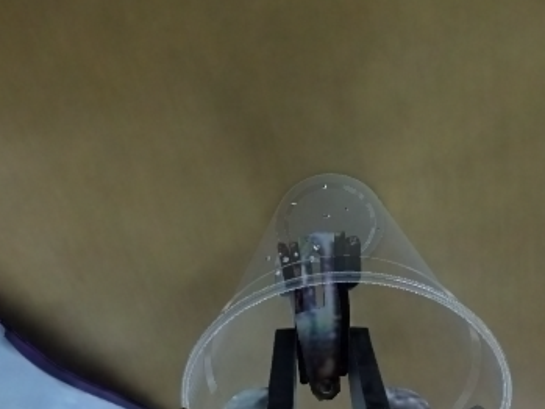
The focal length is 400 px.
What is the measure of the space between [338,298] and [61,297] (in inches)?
7.52

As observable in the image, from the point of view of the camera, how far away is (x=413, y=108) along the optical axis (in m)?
0.19

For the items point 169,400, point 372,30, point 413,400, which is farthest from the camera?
point 169,400

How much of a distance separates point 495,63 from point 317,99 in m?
0.09

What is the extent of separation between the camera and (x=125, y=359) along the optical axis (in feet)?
0.92

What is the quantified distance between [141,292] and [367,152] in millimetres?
160

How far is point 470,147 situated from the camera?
19.7cm

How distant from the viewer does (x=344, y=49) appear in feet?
0.60

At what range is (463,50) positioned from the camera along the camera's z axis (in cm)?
17.8

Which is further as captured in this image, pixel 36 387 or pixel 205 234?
pixel 36 387

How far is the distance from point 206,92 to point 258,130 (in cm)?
3.1

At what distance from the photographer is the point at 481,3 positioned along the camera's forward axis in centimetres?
16.9

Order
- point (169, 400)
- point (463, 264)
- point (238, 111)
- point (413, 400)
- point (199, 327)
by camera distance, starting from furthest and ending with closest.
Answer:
point (169, 400)
point (199, 327)
point (463, 264)
point (238, 111)
point (413, 400)

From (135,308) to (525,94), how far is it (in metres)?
0.25

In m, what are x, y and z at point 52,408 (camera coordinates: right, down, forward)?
(-0.146, 0.135, 0.288)

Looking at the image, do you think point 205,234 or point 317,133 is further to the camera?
point 205,234

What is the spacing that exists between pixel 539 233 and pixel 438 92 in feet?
0.34

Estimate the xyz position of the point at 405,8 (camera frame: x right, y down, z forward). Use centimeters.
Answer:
(6.0, -8.8, 17.3)

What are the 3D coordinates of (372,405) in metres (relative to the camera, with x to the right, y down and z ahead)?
(0.027, 0.054, 0.109)

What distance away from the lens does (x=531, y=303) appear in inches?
9.16

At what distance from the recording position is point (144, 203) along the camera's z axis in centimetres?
22.8

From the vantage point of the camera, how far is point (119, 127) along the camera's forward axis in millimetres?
211

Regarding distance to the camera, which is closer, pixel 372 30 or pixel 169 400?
pixel 372 30
